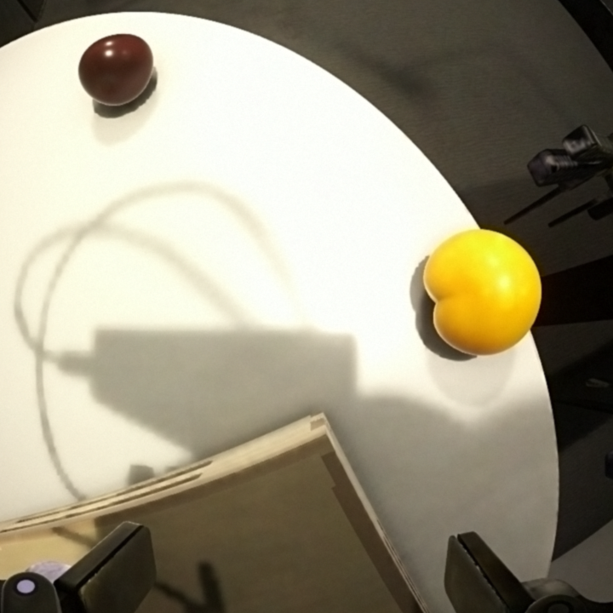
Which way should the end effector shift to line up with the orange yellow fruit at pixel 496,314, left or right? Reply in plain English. In this image, the orange yellow fruit at pixel 496,314 sits on the gripper's right.
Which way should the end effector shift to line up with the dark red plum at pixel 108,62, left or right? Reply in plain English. In this image, the dark red plum at pixel 108,62 sits on the gripper's left.
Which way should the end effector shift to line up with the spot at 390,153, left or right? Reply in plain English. In this image, the spot at 390,153 sits on the gripper's right.
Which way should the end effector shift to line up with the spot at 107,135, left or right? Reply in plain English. In this image, the spot at 107,135 sits on the gripper's left.
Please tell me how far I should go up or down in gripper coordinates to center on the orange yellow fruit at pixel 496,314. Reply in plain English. The up/down offset of the orange yellow fruit at pixel 496,314 from the tool axis, in the gripper frame, is 7.4 centimeters up.
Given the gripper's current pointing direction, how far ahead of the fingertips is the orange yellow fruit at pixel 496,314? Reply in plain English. Along the tool axis, the orange yellow fruit at pixel 496,314 sits beyond the tool tip by 4.1 centimeters.
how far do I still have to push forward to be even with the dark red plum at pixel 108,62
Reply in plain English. Along the tool axis, the dark red plum at pixel 108,62 sits beyond the tool tip by 4.2 centimeters.
